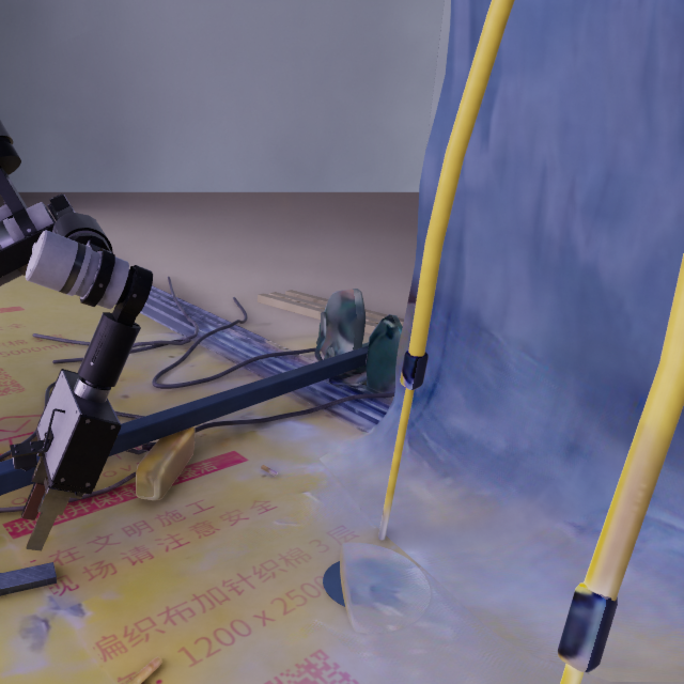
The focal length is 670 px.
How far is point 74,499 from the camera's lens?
94.3 centimetres

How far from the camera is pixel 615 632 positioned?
78.4 cm

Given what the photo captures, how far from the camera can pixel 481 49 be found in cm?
58.8

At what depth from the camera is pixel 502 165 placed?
1.000 meters

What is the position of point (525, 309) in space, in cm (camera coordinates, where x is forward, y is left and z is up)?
(101.2, -27.6, 4.9)

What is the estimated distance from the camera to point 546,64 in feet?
3.027

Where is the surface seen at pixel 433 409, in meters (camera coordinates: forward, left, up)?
(1.128, -0.153, -0.114)

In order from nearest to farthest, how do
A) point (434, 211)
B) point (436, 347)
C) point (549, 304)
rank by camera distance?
point (434, 211) < point (549, 304) < point (436, 347)

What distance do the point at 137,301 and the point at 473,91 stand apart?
1.314 feet

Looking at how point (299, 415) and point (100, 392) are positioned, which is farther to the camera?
point (299, 415)

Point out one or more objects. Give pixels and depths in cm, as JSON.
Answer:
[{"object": "looped dark cable", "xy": [215, 377], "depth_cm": 141.3}, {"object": "yellow block", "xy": [156, 467], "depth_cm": 94.5}, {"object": "dark grey metal bar", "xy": [135, 436], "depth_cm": 97.1}, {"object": "dark blue disc", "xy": [332, 579], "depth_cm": 83.3}]

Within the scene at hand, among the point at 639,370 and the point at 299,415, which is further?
the point at 299,415

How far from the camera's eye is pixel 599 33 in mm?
873

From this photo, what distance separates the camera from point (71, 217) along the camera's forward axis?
0.865 metres

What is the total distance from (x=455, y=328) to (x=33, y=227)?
2.136 feet

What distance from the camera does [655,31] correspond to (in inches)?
32.30

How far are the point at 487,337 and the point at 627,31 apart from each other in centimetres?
45.5

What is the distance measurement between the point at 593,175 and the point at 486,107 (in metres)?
0.199
